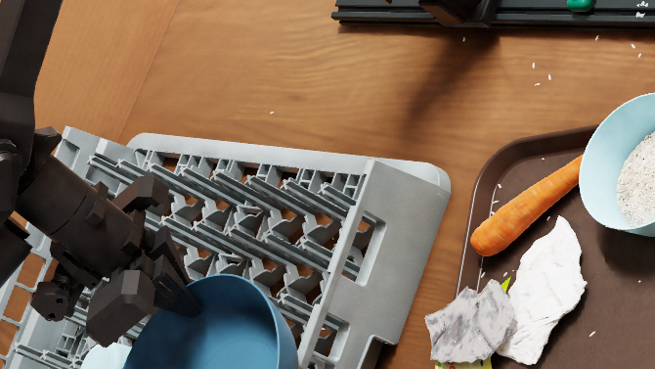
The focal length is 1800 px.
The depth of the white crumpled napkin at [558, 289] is 1.49 metres.
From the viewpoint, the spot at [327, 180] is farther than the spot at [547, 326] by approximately 0.29 metres.
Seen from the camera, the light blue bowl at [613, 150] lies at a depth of 1.49 metres.
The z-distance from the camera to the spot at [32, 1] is 1.43 metres.
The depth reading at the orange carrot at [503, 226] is 1.54 metres.
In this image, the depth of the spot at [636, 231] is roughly 1.42 metres.
